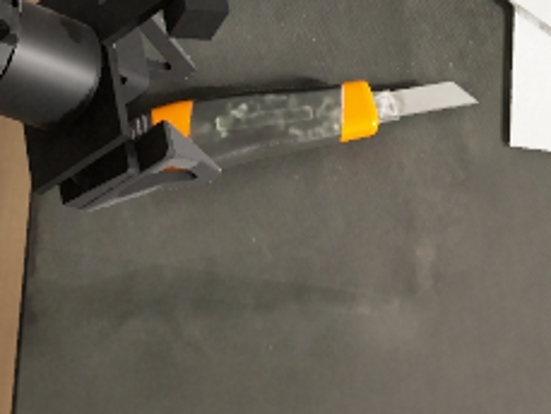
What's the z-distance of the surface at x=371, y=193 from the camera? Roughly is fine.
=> ~0.81 meters
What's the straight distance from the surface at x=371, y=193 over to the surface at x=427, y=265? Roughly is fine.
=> ~0.05 meters
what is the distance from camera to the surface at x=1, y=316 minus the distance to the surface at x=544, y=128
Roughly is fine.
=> ~0.69 meters
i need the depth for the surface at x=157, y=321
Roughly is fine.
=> ~0.77 meters
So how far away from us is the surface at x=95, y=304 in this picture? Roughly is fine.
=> ~0.77 meters
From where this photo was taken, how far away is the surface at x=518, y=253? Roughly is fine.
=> ~0.80 meters
